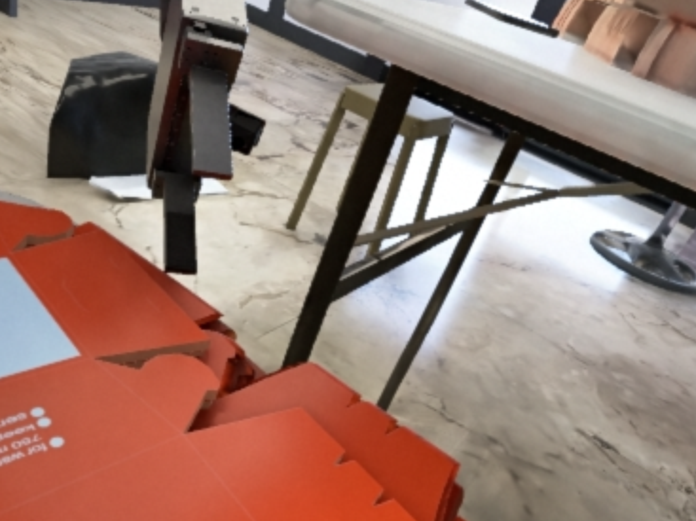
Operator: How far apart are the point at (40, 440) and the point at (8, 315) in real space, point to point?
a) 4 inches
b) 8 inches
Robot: a
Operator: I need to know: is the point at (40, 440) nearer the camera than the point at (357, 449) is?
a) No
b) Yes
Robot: b
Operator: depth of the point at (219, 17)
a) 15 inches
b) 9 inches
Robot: a
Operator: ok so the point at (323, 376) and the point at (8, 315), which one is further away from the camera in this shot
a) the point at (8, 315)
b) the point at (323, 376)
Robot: b
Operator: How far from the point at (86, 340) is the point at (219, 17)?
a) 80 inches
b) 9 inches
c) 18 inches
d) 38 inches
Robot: b
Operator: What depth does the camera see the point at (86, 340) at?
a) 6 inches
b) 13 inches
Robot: b
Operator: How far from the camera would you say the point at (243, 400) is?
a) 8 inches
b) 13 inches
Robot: b
